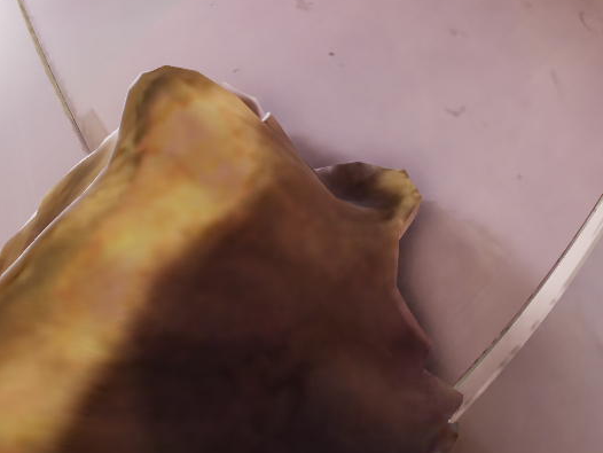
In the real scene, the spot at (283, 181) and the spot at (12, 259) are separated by 7 centimeters, point to point.
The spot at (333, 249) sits 8 centimeters from the camera.
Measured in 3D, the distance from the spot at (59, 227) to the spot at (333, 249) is 5 centimeters.
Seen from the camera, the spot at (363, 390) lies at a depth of 7 centimeters.
